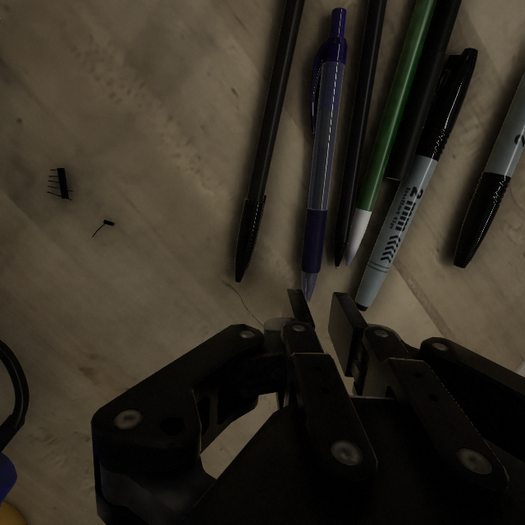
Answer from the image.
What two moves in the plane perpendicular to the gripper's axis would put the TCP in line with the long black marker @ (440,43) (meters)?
right 0.055 meters / up 0.119 meters
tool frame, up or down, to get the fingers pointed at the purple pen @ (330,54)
up
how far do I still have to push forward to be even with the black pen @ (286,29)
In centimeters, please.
roughly 2.7 centimeters
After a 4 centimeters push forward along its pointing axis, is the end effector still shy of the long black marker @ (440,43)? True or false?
false
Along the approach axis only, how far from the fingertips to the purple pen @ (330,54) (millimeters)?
roughly 25 millimeters
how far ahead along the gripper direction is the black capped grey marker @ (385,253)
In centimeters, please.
roughly 2.2 centimeters
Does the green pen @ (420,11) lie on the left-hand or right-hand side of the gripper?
right
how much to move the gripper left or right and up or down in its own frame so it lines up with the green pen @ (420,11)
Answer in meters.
right 0.046 meters / up 0.132 meters
